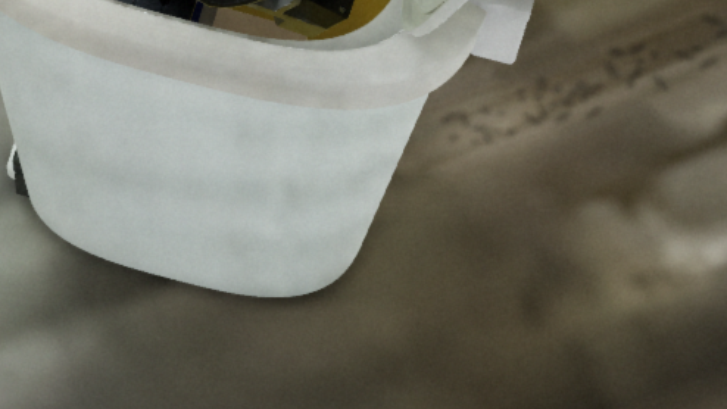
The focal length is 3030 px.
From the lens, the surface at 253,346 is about 194 cm away.
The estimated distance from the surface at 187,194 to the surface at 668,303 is 36 cm.
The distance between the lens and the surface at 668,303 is 197 cm.
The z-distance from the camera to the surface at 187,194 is 180 cm.
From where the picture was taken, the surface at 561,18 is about 204 cm away.
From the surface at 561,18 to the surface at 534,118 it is 8 cm.
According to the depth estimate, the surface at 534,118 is 201 cm from the camera.
